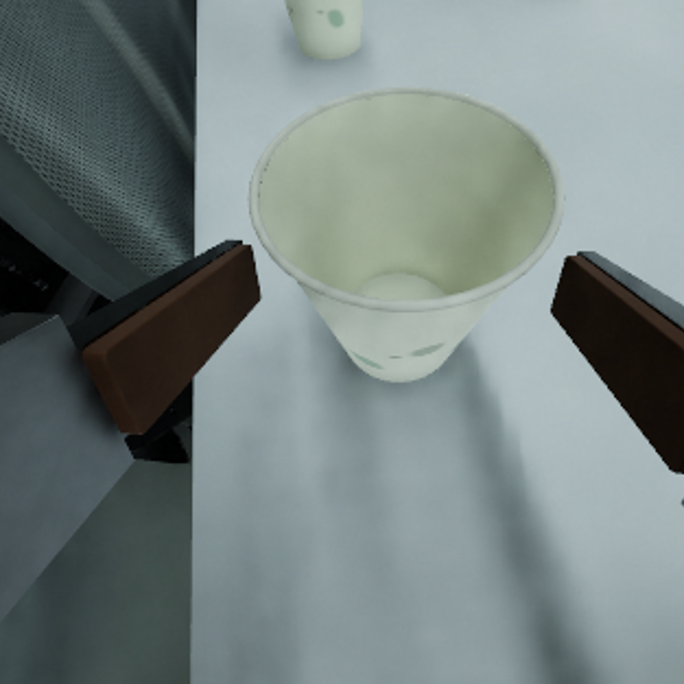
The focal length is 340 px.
Taking 8 centimetres as the threshold, is the paper cup seen at (451, 191) beyond it from the camera? Return a boolean. Answer: True
Camera-wise, point (335, 230) or point (617, 108), which is closer? Answer: Point (335, 230)
i need the depth for point (470, 527)
(in centimeters) No need to be exact. Answer: 12 centimetres
Tell which is farther away: point (140, 184) or point (105, 206). Answer: Point (140, 184)
How far into the scene is point (468, 180), counting from the camera? (in centimeters) No need to be exact. Answer: 10 centimetres
What is the distance between the camera and point (663, 237)? (in centimeters) No need to be exact. Answer: 15 centimetres
